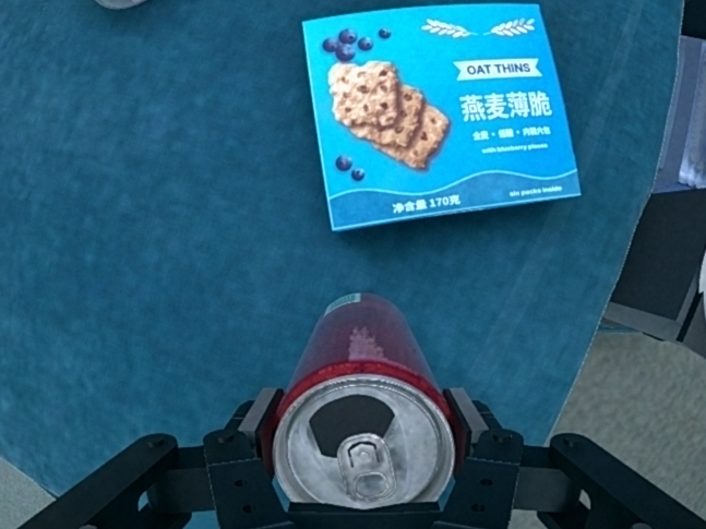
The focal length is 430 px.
does the surface at x=426, y=155 sit further than 10 cm away from the lens yes
Can you measure the red soda can @ x=385, y=439 to the blue cookie box @ x=468, y=109? That's roughly 20.2 cm.
checking depth order, the red soda can @ x=385, y=439 or the blue cookie box @ x=468, y=109 nearer the camera? The red soda can sits closer.
does the surface at x=474, y=132 sit further than 10 cm away from the lens yes
From this vantage point, how far off is the surface at x=534, y=468? The depth is 9.3 cm.
depth of the surface at x=264, y=446 Roughly 11.5 cm from the viewpoint.
Need depth of the surface at x=569, y=469 from the camera. Around 8.6 cm.
Taking depth into account, what's the distance between the surface at x=264, y=446 and the surface at x=133, y=517? 4.5 cm
